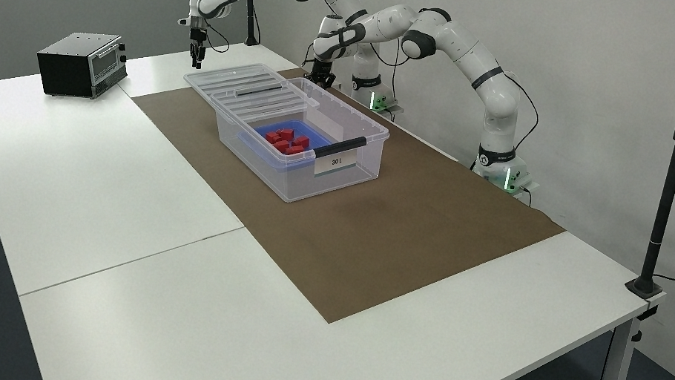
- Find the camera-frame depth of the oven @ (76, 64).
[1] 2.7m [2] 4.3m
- 1
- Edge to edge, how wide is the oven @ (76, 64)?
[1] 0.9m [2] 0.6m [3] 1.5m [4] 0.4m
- 4
